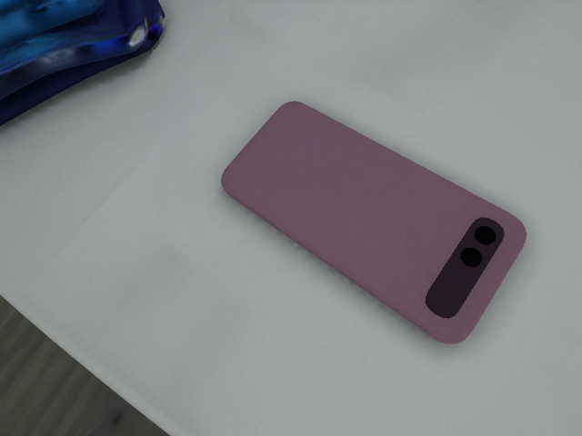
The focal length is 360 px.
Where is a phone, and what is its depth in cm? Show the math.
Position in the image: (305, 157)
Endpoints: (256, 133), (496, 292)
Apparent size = sqrt((496 - 256)^2 + (292 - 133)^2) = 288 px
Actual size: about 15.8 cm
Depth = focal length * actual size / apparent size = 360 * 15.8 / 288 = 19.8 cm
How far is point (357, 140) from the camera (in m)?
0.212
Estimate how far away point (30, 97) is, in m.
0.265
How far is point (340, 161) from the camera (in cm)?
20.8
